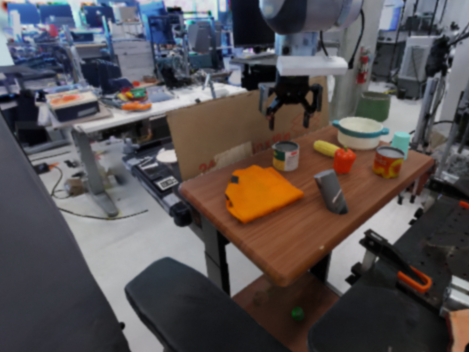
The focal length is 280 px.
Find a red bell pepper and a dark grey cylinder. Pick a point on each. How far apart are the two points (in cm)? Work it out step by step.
Red bell pepper: pixel (345, 157), depth ≈ 64.4 cm
Dark grey cylinder: pixel (335, 205), depth ≈ 53.8 cm
Gap across the image ≈ 10.8 cm
Depth gap = 64.4 - 53.8 = 10.6 cm
Straight-line distance = sqrt(gap across the image^2 + depth gap^2) = sqrt(10.8^2 + 10.6^2) = 15.1 cm
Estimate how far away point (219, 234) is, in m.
0.643
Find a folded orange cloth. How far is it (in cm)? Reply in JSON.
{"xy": [247, 188], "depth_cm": 59.0}
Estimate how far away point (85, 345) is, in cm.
42.8
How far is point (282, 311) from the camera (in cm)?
108.9
